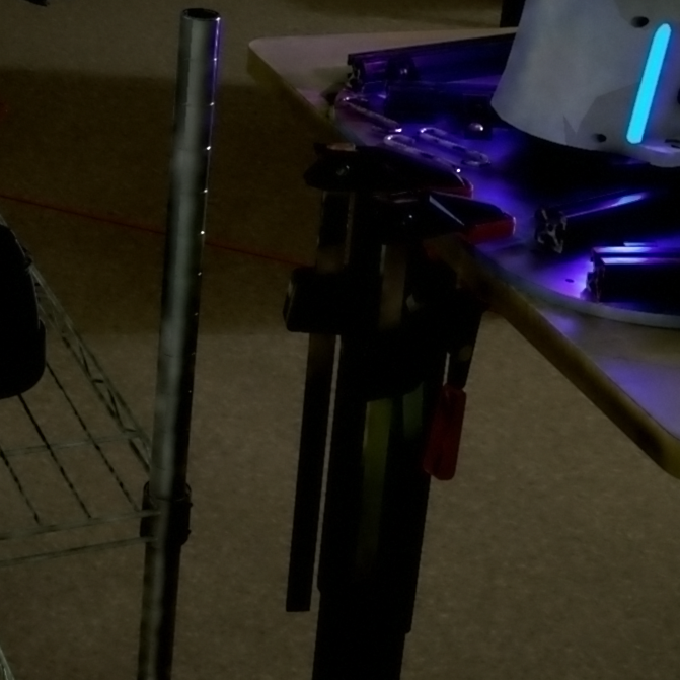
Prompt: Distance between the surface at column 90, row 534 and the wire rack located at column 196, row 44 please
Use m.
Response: 1.22

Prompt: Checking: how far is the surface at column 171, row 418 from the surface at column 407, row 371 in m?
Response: 0.15

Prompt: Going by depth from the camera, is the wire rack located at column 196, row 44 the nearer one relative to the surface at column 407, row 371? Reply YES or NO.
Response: YES

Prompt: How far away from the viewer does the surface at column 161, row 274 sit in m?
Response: 2.73

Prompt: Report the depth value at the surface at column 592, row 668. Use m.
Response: 1.90

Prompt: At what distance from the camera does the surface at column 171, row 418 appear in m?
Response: 1.01

